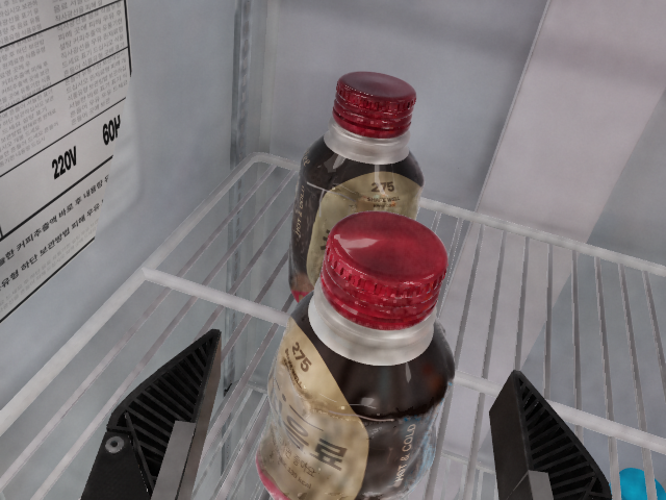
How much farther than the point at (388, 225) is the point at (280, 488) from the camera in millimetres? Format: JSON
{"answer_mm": 41}
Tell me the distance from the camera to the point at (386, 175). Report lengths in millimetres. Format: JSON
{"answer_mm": 271}
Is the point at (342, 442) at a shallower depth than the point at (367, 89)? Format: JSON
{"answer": true}
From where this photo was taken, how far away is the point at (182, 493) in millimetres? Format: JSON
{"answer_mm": 160}
